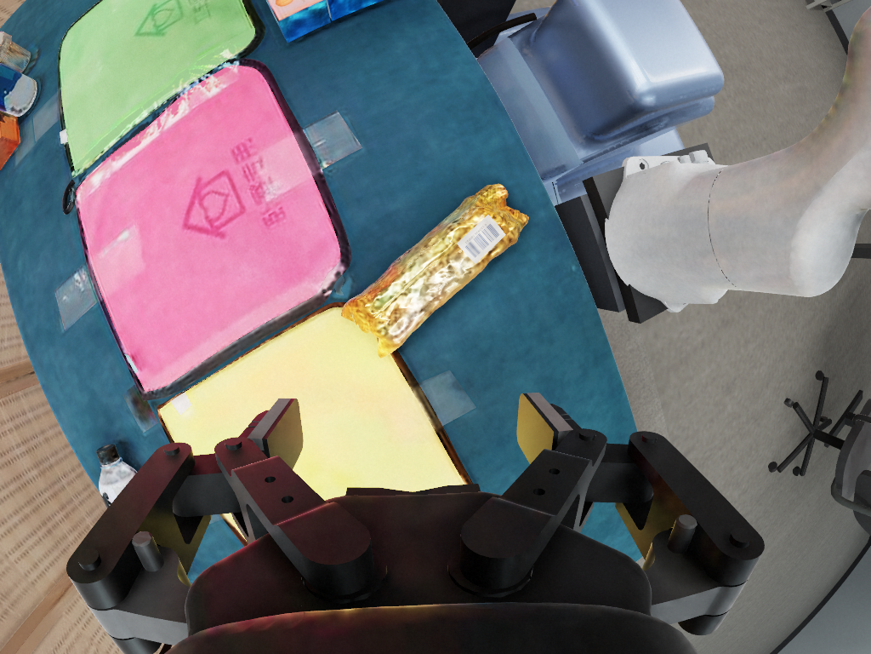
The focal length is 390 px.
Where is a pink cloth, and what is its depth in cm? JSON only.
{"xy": [229, 184], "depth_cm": 34.3}
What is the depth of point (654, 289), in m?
0.366
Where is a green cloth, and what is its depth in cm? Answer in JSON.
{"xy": [110, 47], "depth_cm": 28.6}
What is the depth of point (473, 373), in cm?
40.1
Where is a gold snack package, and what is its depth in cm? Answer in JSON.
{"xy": [468, 230], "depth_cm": 33.4}
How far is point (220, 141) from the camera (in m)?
0.334
